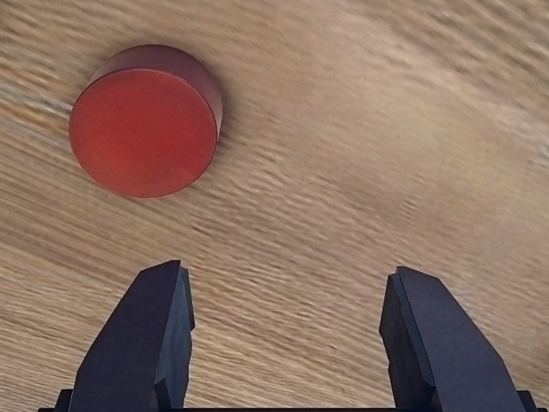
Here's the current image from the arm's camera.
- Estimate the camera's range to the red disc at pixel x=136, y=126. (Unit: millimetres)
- around 140 mm
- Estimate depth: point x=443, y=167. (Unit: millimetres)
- around 165 mm
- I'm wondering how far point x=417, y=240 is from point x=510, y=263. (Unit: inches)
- around 1.4 in
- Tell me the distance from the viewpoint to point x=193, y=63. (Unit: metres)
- around 0.141 m
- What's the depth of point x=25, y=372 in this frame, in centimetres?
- around 22.8 cm
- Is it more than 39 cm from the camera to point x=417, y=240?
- no
